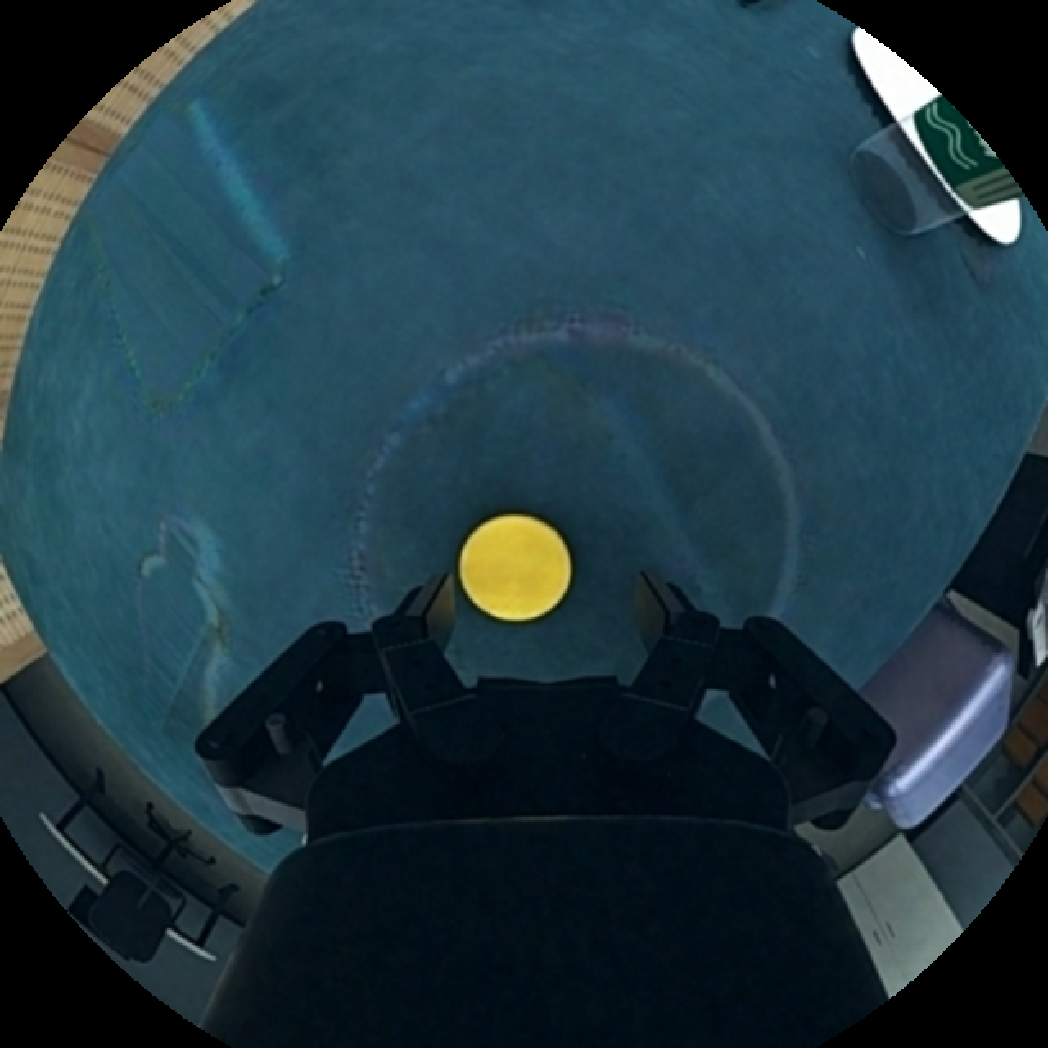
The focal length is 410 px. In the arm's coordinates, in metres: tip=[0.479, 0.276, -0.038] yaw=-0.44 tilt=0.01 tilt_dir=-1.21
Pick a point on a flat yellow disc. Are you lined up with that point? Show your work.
Flat yellow disc: pixel (498, 562)
Where the gripper would land: (543, 570)
Offset right in the image: about -0.020 m
Offset up in the image: about 0.004 m
Image right, in the arm's axes = (cos(yaw), sin(yaw)) = (cos(-0.44), sin(-0.44)) = (0.905, -0.426)
Image up, in the arm's axes = (-sin(yaw), cos(yaw)) = (0.426, 0.905)
Move = offset right * image right + offset up * image up = -0.020 * (0.905, -0.426) + 0.004 * (0.426, 0.905) = (-0.016, 0.012) m
Target = tip + move = (0.479, 0.276) + (-0.016, 0.012) = (0.463, 0.288) m
Distance to move = sqrt((-0.016)^2 + 0.012^2) = 0.02000 m
Lined up (within 0.02 m)? 0.02000 >= 0.02, so no
